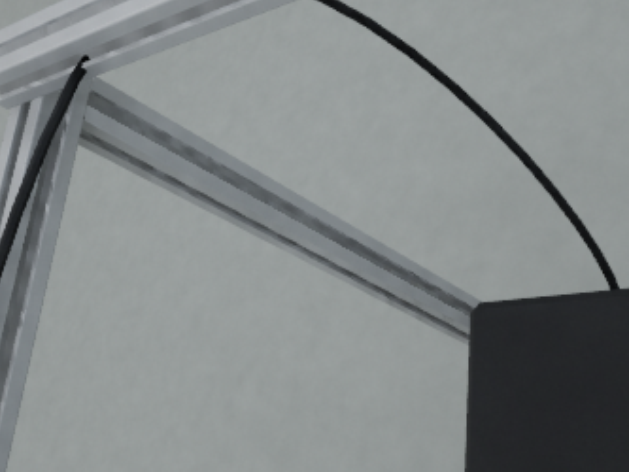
Q: In three-dimensional space, how far apart are the surface at (2, 321) and the surface at (189, 21)? Tell me briefly.
A: Approximately 11.7 centimeters.
Q: Any idea how far the surface at (12, 267) is from the surface at (170, 157)? Tell me briefly.
A: ~9.0 centimeters
Q: quick check: the surface at (165, 4) or the surface at (395, 303) closer to cam? Tell me briefly.
A: Looks like the surface at (165, 4).
Q: For the log: distance between the surface at (165, 4) and the surface at (571, 463)? Tell me briefly.
A: Straight line: 26.0 centimeters.
Q: In terms of distance to the camera, which is greater: the surface at (12, 267) or the surface at (170, 157)? Answer in a sentence.
A: The surface at (170, 157) is further.
Q: How far into the scene is the surface at (189, 21), counting from the camera? Answer in a sentence.
A: Its depth is about 28.2 centimeters.
Q: Need depth of the surface at (2, 321) from the camera. Tell me briefly.
A: Approximately 31.2 centimeters.
